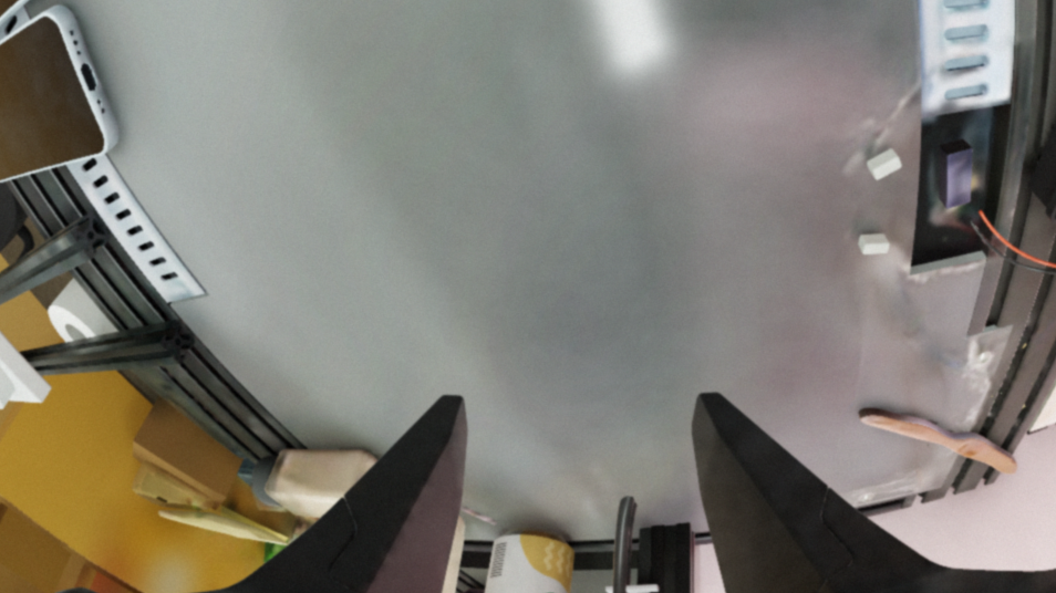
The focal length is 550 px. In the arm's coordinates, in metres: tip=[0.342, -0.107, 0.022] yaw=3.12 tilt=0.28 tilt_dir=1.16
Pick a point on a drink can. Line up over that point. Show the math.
Drink can: at (515, 591)
Where the gripper would land: (601, 159)
Error right in the image ~ -0.037 m
Error up in the image ~ -0.315 m
Image right, in the arm's axes = (cos(yaw), sin(yaw)) = (cos(3.12), sin(3.12)) = (-1.000, 0.022)
Image up, in the arm's axes = (-sin(yaw), cos(yaw)) = (-0.022, -1.000)
Move = error right * image right + error up * image up = -0.037 * (-1.000, 0.022) + (-0.315) * (-0.022, -1.000) = (0.044, 0.314) m
Target = tip + move = (0.342, -0.107) + (0.044, 0.314) = (0.386, 0.207) m
Distance to move = sqrt(0.044**2 + 0.314**2) = 0.317 m
Lined up to begin with (within 0.02 m)? 0.317 >= 0.02, so no
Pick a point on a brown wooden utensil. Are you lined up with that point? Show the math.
Brown wooden utensil: at (930, 433)
Where the gripper would land: (601, 159)
Error right in the image ~ 0.208 m
Error up in the image ~ -0.155 m
Image right, in the arm's axes = (cos(yaw), sin(yaw)) = (cos(3.12), sin(3.12)) = (-1.000, 0.022)
Image up, in the arm's axes = (-sin(yaw), cos(yaw)) = (-0.022, -1.000)
Move = error right * image right + error up * image up = 0.208 * (-1.000, 0.022) + (-0.155) * (-0.022, -1.000) = (-0.205, 0.160) m
Target = tip + move = (0.342, -0.107) + (-0.205, 0.160) = (0.137, 0.053) m
Distance to move = sqrt((-0.205)**2 + 0.160**2) = 0.260 m
Lined up (within 0.02 m)? 0.260 >= 0.02, so no
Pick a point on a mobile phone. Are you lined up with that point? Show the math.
Mobile phone: at (40, 99)
Where the gripper would land: (601, 159)
Error right in the image ~ -0.260 m
Error up in the image ~ 0.038 m
Image right, in the arm's axes = (cos(yaw), sin(yaw)) = (cos(3.12), sin(3.12)) = (-1.000, 0.022)
Image up, in the arm's axes = (-sin(yaw), cos(yaw)) = (-0.022, -1.000)
Move = error right * image right + error up * image up = -0.260 * (-1.000, 0.022) + 0.038 * (-0.022, -1.000) = (0.259, -0.044) m
Target = tip + move = (0.342, -0.107) + (0.259, -0.044) = (0.601, -0.151) m
Distance to move = sqrt(0.259**2 + (-0.044)**2) = 0.263 m
Lined up (within 0.02 m)? 0.263 >= 0.02, so no
